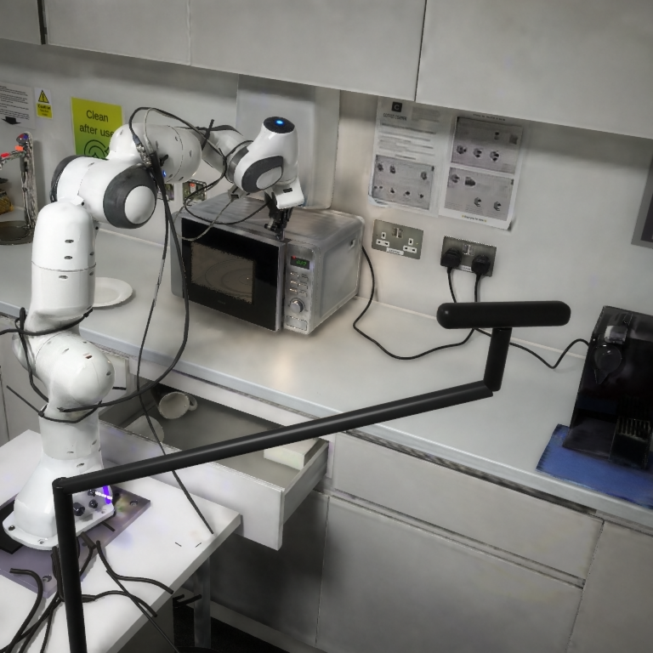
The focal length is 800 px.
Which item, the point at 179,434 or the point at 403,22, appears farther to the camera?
the point at 179,434

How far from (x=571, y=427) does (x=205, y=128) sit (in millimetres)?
1036

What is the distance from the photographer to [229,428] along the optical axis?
2043 millimetres

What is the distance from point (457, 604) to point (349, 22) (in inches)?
52.90

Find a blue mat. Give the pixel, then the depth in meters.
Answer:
[569,460], 1.674 meters

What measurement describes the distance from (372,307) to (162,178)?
970 mm

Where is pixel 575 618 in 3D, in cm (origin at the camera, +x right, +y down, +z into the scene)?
(53.9, 63.2, 172.8)

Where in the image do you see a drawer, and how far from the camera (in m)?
(473, 502), 1.729 m

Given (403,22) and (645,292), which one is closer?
(403,22)

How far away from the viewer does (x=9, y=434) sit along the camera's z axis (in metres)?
2.379

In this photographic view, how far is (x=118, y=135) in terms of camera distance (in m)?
1.451

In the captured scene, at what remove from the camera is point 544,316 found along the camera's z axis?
38.93 inches

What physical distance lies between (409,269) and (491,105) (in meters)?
0.641

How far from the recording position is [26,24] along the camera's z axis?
2.102m

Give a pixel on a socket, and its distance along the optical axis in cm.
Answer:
[465, 259], 213.9 cm

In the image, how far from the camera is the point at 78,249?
139.0cm

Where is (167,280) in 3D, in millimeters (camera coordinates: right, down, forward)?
(-468, -137, 2357)

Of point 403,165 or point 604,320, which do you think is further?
point 403,165

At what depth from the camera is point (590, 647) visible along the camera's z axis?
1.736 m

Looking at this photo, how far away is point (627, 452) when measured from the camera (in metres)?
1.647
